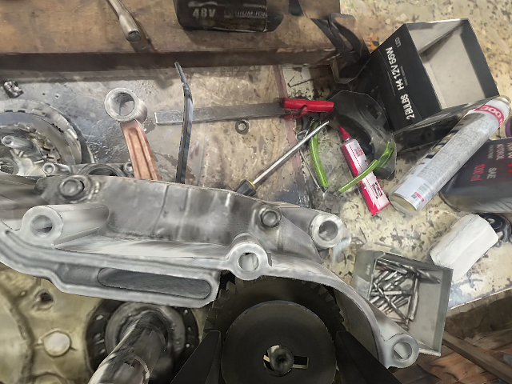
fingertips to the white spray can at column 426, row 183 (inches)	12.3
fingertips to the grey parts bin at column 435, row 298 (inches)	12.4
fingertips to the dark curved cover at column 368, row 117 (inches)	11.5
fingertips to the black carton at column 434, row 70 (inches)	16.1
fingertips to the white rectangular block at column 446, row 250 (inches)	13.4
fingertips to the file at column 228, row 112 (inches)	10.1
